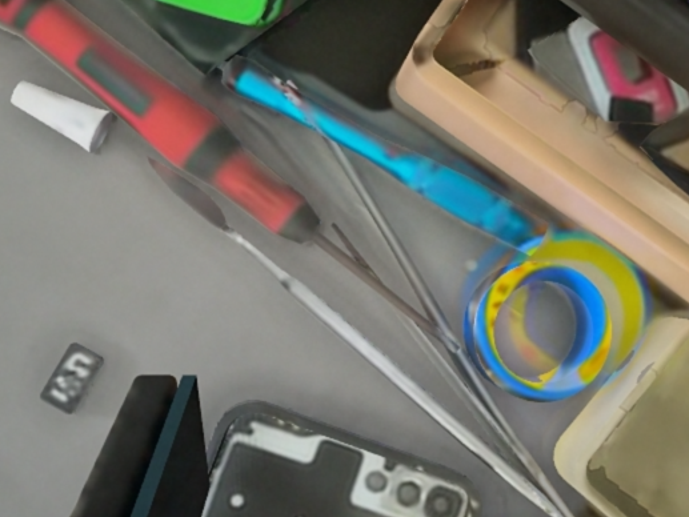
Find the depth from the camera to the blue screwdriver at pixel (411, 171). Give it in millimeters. 317 mm
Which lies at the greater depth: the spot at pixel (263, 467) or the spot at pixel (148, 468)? the spot at pixel (263, 467)
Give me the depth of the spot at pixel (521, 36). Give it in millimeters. 326 mm
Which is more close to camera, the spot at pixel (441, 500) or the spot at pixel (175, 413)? the spot at pixel (175, 413)
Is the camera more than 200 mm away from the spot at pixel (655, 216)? yes
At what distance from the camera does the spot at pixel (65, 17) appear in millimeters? 306 mm
